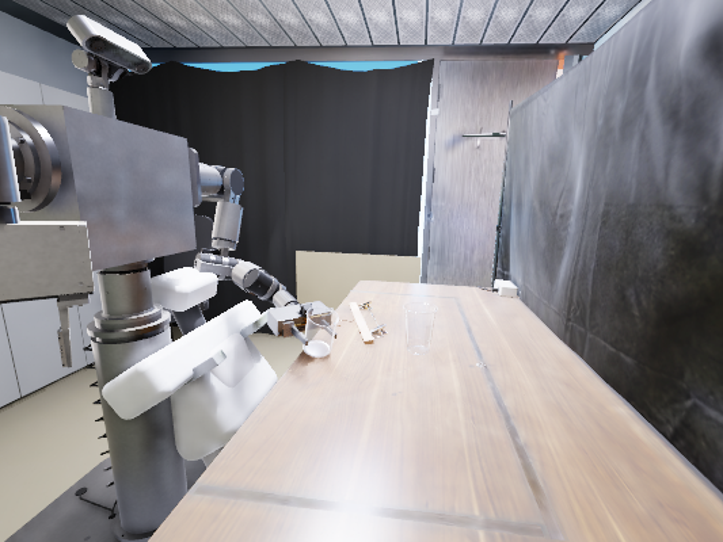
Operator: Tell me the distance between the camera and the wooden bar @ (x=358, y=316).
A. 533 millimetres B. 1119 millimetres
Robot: B
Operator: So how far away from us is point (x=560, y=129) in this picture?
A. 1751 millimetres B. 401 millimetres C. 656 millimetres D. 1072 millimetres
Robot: D
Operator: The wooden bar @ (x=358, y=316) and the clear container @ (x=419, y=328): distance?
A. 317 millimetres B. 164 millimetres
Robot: A
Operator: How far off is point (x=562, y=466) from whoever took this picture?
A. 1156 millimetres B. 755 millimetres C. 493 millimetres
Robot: C
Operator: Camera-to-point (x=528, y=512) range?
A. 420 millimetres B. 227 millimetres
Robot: A
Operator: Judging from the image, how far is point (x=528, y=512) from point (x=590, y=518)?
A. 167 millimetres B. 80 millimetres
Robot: B
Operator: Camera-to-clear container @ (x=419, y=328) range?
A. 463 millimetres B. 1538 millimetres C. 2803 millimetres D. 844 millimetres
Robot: D
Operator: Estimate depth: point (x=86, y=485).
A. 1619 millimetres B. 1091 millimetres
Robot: B
